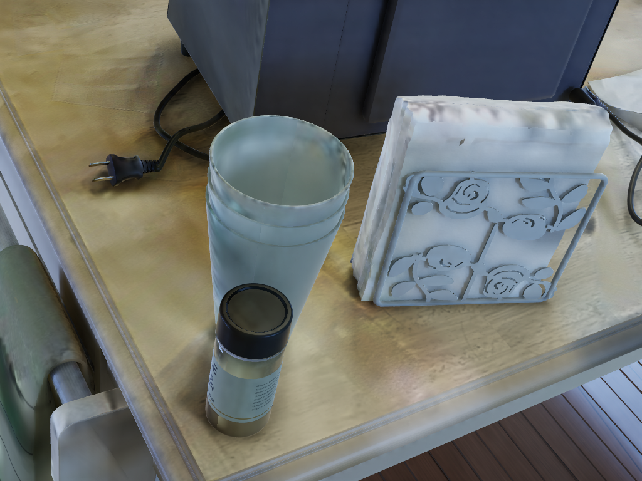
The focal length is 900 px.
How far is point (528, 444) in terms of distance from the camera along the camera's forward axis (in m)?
1.755

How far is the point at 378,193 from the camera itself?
0.653 meters

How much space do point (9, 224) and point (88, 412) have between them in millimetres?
251

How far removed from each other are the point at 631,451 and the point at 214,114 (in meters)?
1.298

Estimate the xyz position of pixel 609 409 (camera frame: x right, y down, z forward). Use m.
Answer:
(0.595, 0.350, 1.851)

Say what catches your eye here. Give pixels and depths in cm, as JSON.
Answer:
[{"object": "jar", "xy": [255, 367], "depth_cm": 53.7}, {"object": "light blue cup", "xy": [319, 228], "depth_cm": 54.2}, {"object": "black power cord", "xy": [115, 168], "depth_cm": 73.2}]

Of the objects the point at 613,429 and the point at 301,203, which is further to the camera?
the point at 613,429

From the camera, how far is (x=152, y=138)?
802 millimetres

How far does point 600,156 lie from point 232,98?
0.318 m

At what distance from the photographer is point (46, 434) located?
766 millimetres

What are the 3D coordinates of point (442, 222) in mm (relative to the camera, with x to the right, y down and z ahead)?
(88, -13, 648)

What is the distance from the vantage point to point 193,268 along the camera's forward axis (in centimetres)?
69.3

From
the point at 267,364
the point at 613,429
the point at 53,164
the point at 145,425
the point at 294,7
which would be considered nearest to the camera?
the point at 267,364

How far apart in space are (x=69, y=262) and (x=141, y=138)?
0.524 ft

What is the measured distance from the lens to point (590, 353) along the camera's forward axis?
70.2 centimetres

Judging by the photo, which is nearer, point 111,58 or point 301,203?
point 301,203

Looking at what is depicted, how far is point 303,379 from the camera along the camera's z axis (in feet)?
2.074

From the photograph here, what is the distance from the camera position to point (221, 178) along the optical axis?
52.8cm
